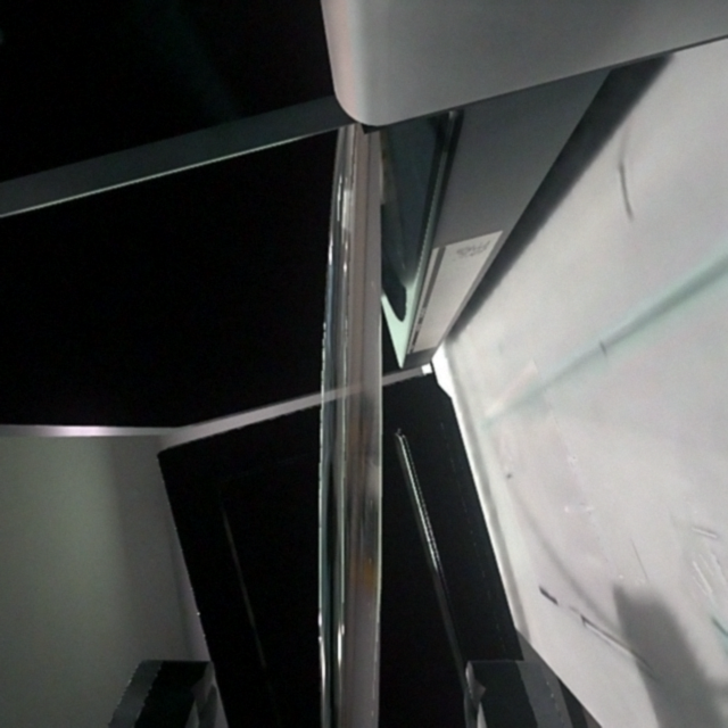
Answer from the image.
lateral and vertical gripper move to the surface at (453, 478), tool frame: right 3.8 inches and down 6.5 inches
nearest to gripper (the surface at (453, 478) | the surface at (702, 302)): the surface at (702, 302)
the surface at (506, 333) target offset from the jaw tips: right 3.8 inches, up 0.9 inches and forward 8.6 inches
